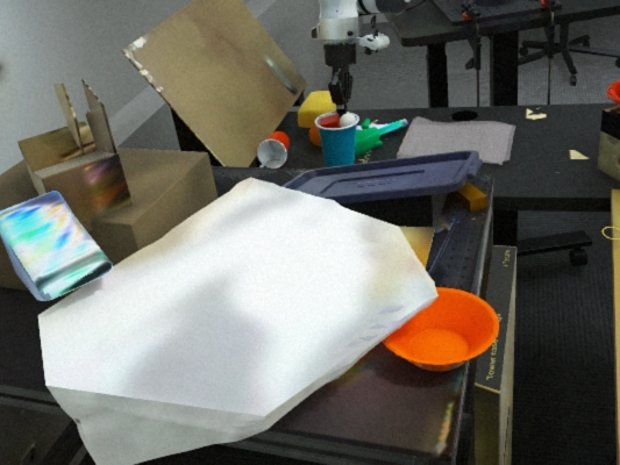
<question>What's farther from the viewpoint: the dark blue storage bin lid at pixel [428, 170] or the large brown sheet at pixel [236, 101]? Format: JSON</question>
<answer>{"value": "large brown sheet"}</answer>
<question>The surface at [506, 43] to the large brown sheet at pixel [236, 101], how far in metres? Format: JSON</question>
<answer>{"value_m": 0.81}</answer>
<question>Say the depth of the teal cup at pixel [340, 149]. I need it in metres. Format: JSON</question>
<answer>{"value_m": 1.61}</answer>
